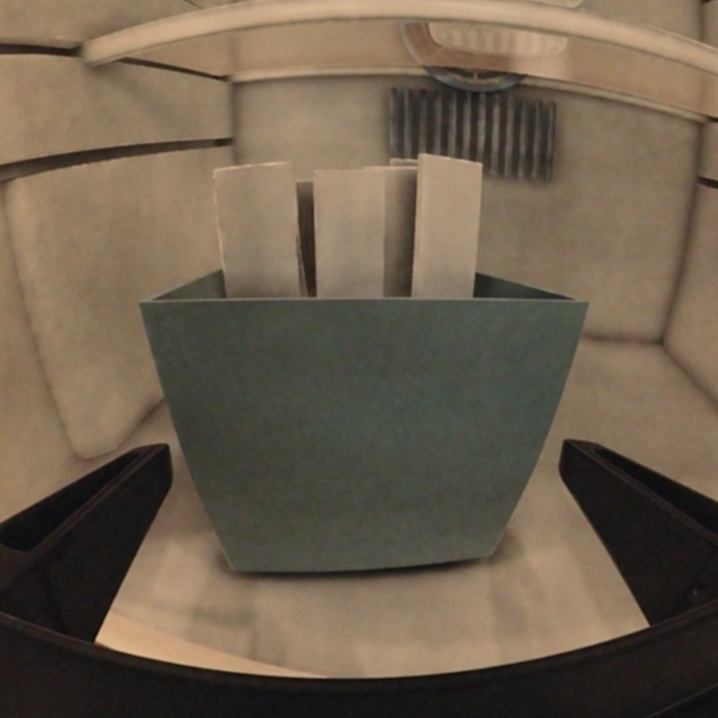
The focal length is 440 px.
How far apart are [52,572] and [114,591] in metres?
0.021

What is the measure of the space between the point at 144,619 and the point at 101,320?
105mm

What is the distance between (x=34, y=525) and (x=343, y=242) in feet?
0.298

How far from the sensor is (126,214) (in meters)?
0.147

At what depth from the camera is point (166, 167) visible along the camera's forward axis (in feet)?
0.551

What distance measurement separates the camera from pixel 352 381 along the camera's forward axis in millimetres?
77

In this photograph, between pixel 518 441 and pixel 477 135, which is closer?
pixel 518 441

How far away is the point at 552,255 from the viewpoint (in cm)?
23.5

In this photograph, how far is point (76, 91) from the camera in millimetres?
104

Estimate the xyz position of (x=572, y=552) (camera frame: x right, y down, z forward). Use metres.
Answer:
(0.067, 0.061, 0.117)

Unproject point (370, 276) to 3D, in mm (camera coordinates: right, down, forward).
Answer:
(3, -21, 109)

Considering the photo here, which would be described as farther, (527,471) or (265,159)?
(265,159)

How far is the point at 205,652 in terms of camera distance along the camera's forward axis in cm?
9.2

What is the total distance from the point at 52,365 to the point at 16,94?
3.61 inches

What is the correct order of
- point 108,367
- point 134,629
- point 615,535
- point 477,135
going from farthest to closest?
point 477,135 → point 108,367 → point 134,629 → point 615,535

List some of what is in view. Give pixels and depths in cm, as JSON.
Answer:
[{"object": "refrigerator shelf", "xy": [315, 42], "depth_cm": 14.5}]

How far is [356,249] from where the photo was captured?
0.343ft

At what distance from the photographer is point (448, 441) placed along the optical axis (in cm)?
8.7
